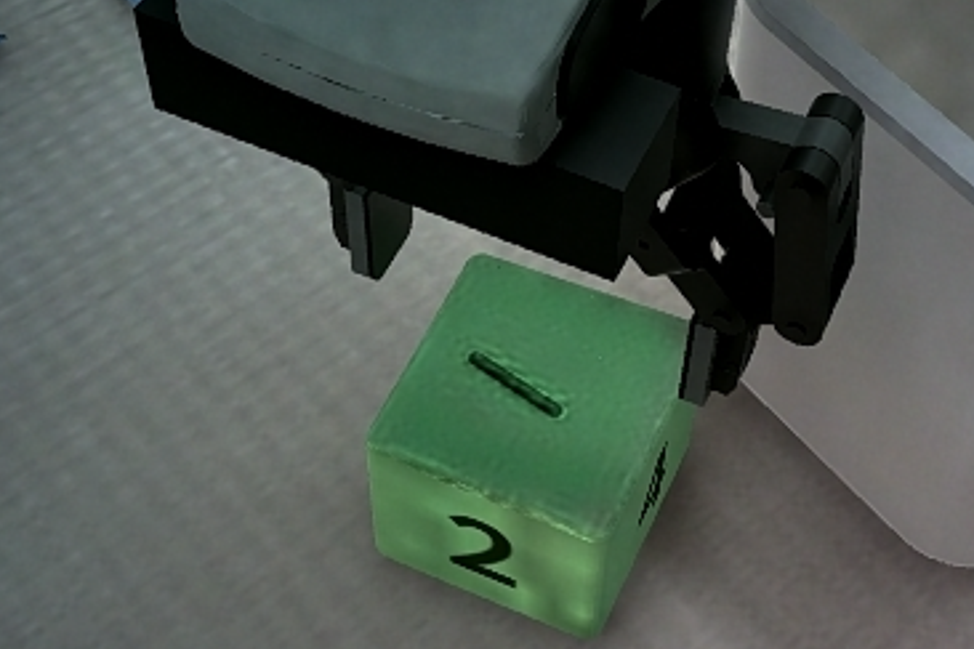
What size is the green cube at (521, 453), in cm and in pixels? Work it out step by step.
Physical span ≈ 9.5 cm
Edges: (464, 590), (591, 287)
Apparent span = √((591 − 464)² + (590 − 287)²) = 329 px
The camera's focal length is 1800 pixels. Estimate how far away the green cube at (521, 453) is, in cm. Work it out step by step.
Distance from the camera = focal length × physical span ÷ apparent span = 1800 × 9.5 ÷ 329 = 52.0 cm
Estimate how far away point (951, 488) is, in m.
0.507
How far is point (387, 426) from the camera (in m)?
0.483
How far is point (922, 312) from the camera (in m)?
0.468
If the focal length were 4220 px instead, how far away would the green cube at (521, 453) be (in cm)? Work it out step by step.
Distance from the camera = focal length × physical span ÷ apparent span = 4220 × 9.5 ÷ 329 = 121.9 cm
